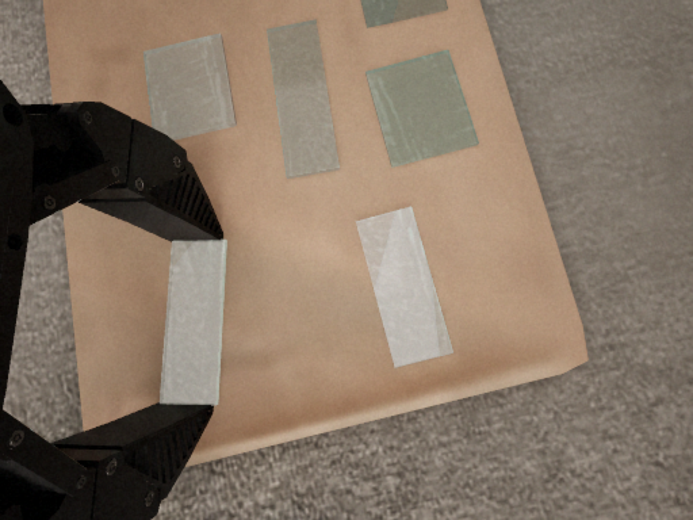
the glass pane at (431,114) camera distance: 19.3 cm
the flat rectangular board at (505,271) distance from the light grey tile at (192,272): 15.1 cm
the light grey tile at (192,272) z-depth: 18.9 cm
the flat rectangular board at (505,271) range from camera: 18.1 cm
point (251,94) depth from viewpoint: 20.6 cm
